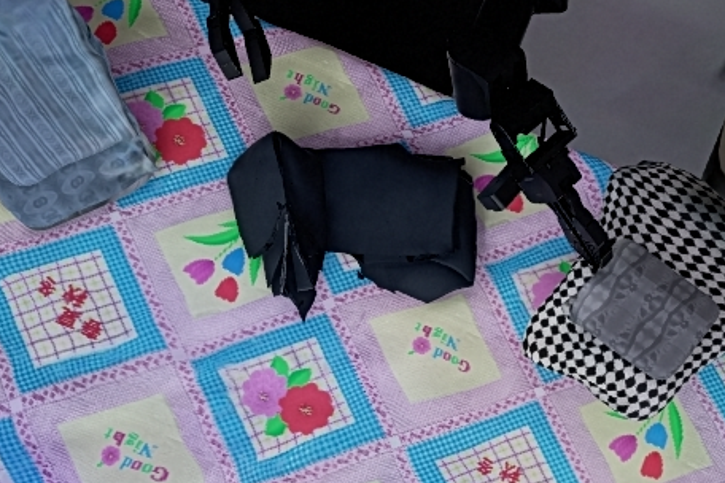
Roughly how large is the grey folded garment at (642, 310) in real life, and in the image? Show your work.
Real size ~ 18.2 cm
Edge pixels: (594, 275), (694, 349)
Size in the image = sqrt((694 - 594)**2 + (349 - 275)**2) = 124 px
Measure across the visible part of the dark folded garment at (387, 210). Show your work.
Real size ~ 36.7 cm
Edge pixels: (240, 233), (475, 197)
Size in the image = sqrt((475 - 240)**2 + (233 - 197)**2) = 238 px
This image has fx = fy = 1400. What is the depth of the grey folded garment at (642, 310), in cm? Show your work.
Distance from the camera = focal length * real size / size in the image = 1400 * 18.2 / 124 = 205.5 cm
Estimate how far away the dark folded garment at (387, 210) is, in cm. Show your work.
Distance from the camera = focal length * real size / size in the image = 1400 * 36.7 / 238 = 215.9 cm
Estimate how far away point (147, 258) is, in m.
2.12
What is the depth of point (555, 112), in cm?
197.9
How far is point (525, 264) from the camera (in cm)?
221.6
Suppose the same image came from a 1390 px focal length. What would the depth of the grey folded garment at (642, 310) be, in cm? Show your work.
Distance from the camera = focal length * real size / size in the image = 1390 * 18.2 / 124 = 204.0 cm
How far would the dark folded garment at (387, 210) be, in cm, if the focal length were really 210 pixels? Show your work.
Distance from the camera = focal length * real size / size in the image = 210 * 36.7 / 238 = 32.4 cm
